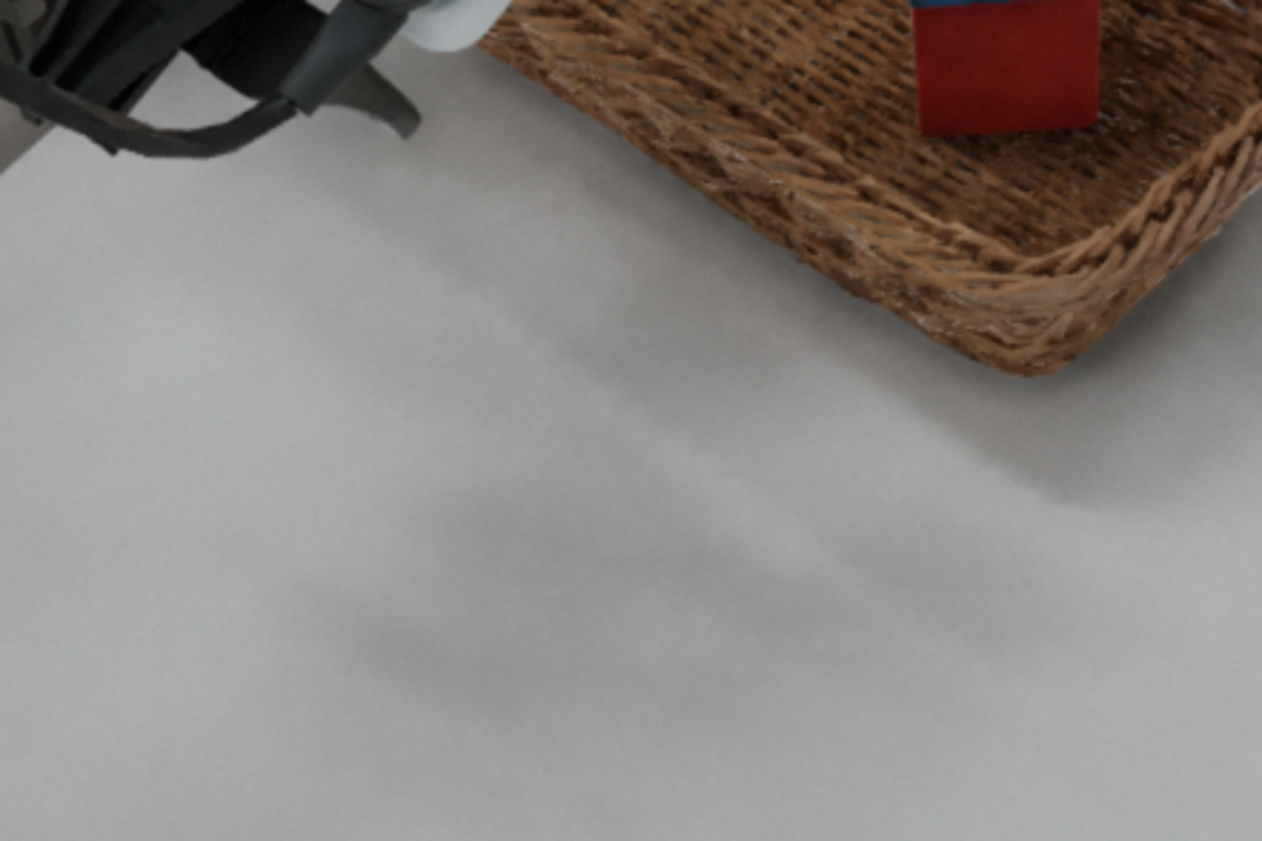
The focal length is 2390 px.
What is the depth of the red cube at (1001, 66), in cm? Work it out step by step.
Actual size ≈ 4.9 cm
Opposite edges: (915, 73), (1098, 60)
Apparent size = √((1098 - 915)² + (73 - 60)²) = 183 px
Distance from the camera = focal length × actual size / apparent size = 2390 × 4.9 / 183 = 64.0 cm
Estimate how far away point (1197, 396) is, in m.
0.626
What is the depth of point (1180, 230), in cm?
57.6
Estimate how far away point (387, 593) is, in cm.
59.8
